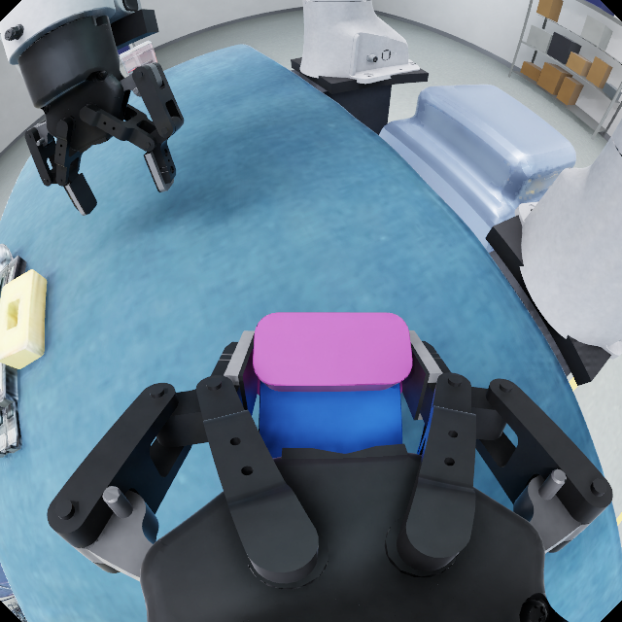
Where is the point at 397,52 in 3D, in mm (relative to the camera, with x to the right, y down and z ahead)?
(152, -450, 354)

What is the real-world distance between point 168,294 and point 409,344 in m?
0.22

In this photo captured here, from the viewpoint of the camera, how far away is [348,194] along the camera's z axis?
274 mm

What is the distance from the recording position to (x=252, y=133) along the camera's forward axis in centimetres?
33.4

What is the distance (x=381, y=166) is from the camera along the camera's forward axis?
29.0 centimetres

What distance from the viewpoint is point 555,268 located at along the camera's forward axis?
175 mm

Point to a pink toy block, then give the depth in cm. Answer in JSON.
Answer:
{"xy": [373, 357], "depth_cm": 10.4}

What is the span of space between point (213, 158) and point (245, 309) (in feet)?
0.72

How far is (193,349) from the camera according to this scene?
22.1cm

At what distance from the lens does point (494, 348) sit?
0.20 metres

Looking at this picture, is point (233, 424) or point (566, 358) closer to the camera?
point (233, 424)

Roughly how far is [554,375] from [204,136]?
49.7 cm

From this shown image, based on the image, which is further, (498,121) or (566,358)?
(498,121)

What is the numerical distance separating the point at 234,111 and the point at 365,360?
44.2 centimetres

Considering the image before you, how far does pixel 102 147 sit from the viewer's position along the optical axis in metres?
0.39

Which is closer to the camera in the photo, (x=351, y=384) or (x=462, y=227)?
(x=351, y=384)

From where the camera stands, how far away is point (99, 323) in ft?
0.78

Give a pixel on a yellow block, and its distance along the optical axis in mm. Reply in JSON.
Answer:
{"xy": [19, 329], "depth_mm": 209}

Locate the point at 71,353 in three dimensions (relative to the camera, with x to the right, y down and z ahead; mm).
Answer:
(-245, 43, 227)
